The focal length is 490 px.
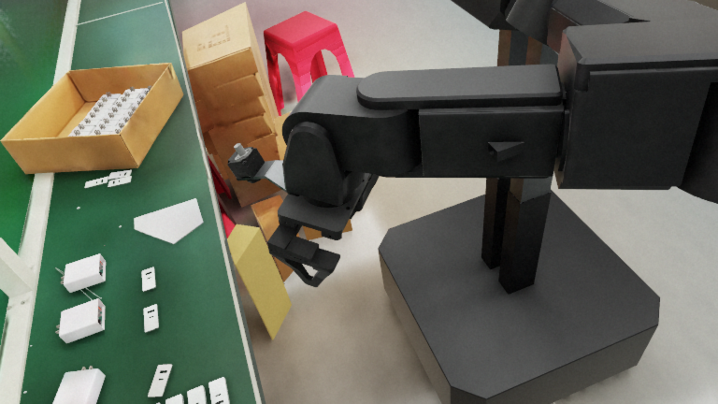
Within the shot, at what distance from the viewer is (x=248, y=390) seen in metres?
0.718

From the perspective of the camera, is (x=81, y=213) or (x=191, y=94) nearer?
(x=81, y=213)

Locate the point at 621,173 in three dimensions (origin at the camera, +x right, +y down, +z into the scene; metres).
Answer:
(0.183, -0.020, 0.345)

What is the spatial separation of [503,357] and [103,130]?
1.113 meters

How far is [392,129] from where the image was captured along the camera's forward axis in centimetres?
37.5

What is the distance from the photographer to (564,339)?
4.051 ft

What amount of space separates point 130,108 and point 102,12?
0.972 m

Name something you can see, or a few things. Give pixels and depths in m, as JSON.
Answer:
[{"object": "flat white sheet", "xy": [178, 222], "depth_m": 0.995}, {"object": "brown cardboard box", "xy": [50, 147], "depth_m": 1.129}, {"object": "white charger shell", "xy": [85, 320], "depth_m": 0.817}, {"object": "white faceplate", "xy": [157, 388], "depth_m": 0.734}]

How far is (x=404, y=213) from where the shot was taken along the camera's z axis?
1.961 meters

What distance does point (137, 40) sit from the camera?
1683 millimetres

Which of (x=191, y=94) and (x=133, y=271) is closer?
(x=133, y=271)

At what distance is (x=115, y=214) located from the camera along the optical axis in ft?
3.416

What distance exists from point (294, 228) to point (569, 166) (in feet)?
0.821

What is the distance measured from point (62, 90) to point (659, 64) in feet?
4.663

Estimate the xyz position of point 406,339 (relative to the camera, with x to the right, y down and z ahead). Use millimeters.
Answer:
(150, 435, 1566)

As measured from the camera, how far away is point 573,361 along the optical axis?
119.2 cm

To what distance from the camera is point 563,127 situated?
34.4cm
